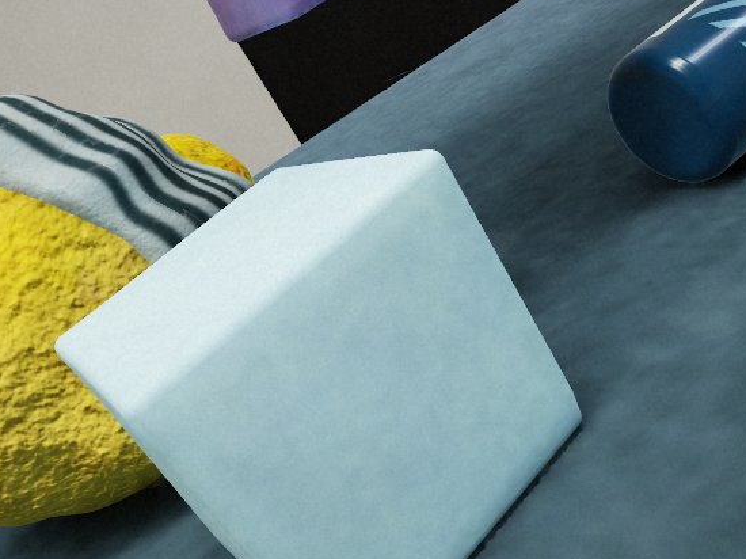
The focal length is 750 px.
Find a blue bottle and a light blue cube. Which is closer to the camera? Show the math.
Blue bottle: at (695, 75), depth ≈ 19.9 cm
Light blue cube: at (301, 307), depth ≈ 12.2 cm
Compare the depths: 12.2 < 19.9
Closer: light blue cube
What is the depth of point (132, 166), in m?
0.205
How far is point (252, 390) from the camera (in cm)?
11.8
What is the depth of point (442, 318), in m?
0.138
